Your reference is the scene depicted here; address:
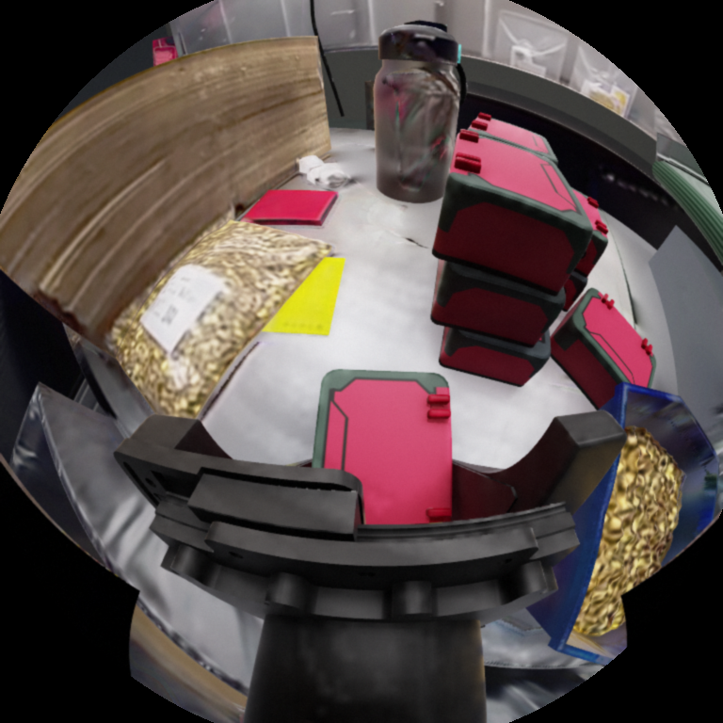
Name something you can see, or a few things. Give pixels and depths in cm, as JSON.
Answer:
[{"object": "dark water bottle", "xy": [421, 133], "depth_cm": 20.6}, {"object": "crumpled white tissue", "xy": [314, 172], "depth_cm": 32.3}]

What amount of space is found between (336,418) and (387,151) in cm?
29.2

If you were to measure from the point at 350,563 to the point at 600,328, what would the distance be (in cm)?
23.7

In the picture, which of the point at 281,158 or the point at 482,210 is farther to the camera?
the point at 281,158

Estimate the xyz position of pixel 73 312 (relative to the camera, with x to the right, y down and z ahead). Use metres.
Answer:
(-0.267, -0.046, 0.143)

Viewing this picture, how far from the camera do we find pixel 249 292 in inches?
8.17

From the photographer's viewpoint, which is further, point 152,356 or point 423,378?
point 152,356

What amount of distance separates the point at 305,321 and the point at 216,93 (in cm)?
29.5

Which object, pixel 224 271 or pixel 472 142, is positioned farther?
pixel 224 271

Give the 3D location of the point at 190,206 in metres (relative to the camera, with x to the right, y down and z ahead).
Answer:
(-0.192, -0.174, 0.225)

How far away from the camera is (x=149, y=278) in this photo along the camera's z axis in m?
0.216

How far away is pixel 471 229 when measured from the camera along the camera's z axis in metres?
0.103

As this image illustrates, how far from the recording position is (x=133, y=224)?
171 millimetres

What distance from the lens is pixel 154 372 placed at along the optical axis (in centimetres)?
18.8

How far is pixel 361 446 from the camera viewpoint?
129 mm

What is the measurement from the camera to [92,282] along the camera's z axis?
15.4cm

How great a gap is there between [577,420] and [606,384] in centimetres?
17.9

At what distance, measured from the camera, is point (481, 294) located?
126mm
